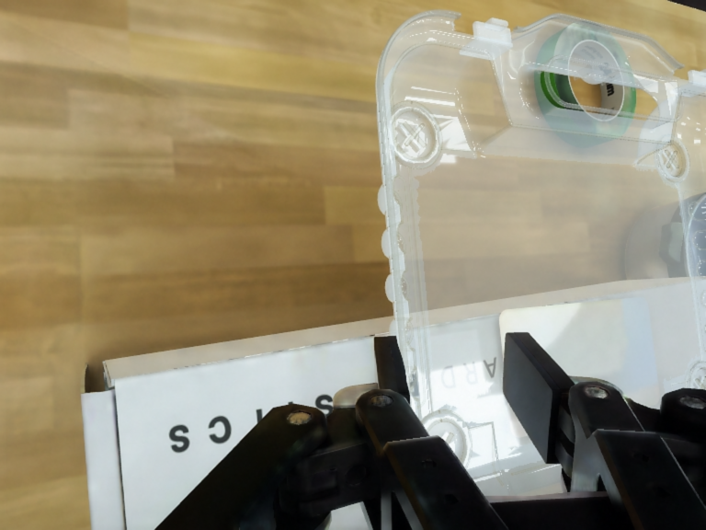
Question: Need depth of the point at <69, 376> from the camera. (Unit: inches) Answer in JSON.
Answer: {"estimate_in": 11.2}

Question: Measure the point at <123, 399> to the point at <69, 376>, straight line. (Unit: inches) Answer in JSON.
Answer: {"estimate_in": 4.5}

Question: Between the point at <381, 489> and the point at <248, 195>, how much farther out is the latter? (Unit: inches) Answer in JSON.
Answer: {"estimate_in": 9.3}

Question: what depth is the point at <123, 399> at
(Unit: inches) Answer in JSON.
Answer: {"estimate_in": 7.6}

